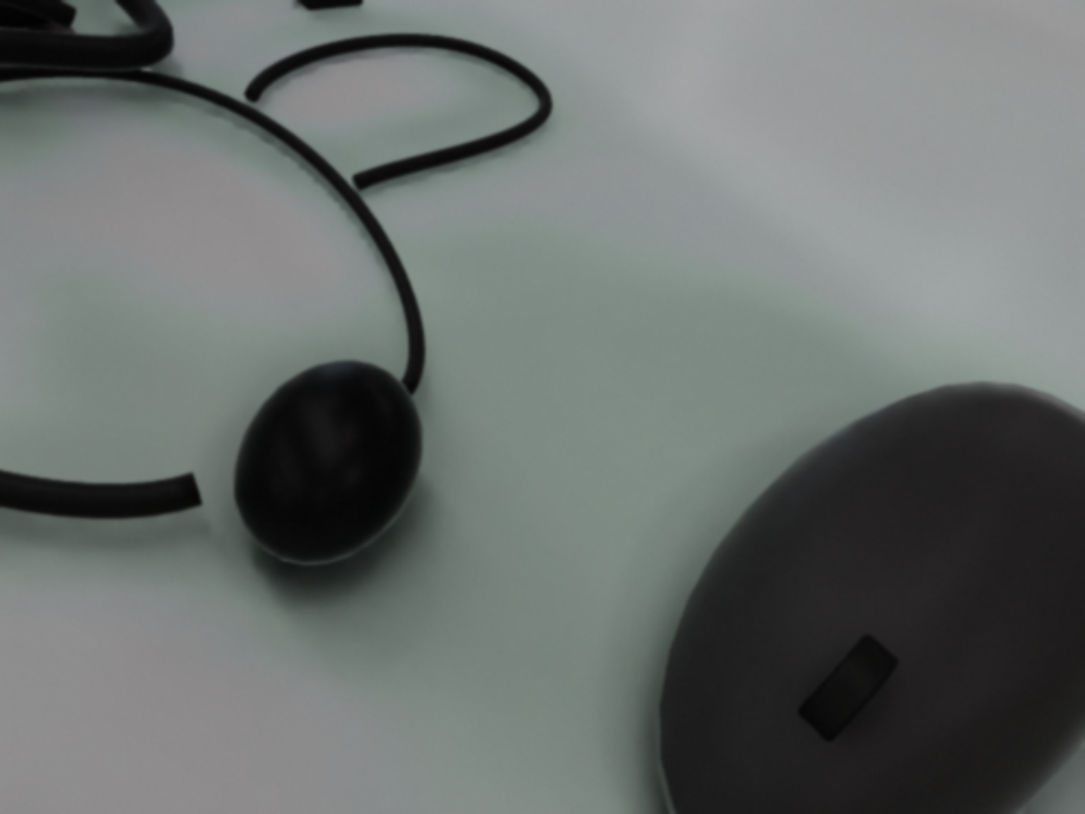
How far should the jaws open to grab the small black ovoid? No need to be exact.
It measures about 4 centimeters.
